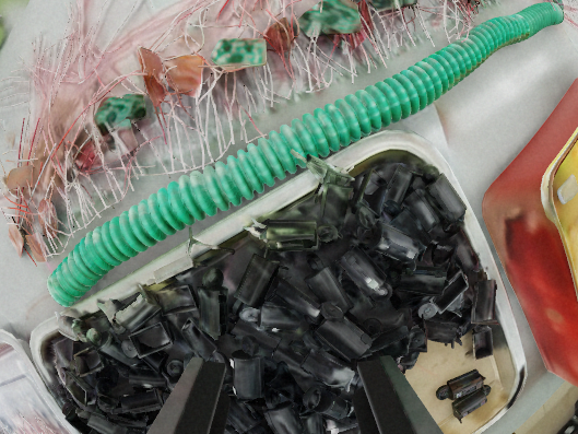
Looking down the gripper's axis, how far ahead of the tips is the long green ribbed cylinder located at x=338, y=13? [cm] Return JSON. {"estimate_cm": 8.5}
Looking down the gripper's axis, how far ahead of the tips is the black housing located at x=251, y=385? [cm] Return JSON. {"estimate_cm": 3.7}
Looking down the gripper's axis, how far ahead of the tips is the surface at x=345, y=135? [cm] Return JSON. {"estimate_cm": 7.9}
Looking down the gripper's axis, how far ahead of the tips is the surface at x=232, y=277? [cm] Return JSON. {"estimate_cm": 7.0}
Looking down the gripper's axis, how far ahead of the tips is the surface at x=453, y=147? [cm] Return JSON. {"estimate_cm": 10.2}
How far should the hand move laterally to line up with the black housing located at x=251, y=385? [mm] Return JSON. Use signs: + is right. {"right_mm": -19}
